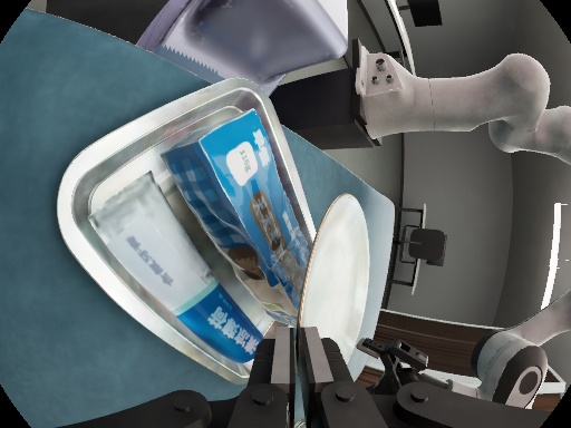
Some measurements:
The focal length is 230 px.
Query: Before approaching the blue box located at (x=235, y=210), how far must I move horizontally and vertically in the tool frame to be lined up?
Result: Left by 1.2 in / up by 2.3 in.
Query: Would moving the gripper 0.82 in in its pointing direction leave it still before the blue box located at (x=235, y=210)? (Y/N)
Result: Y.
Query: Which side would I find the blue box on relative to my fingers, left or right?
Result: Left.
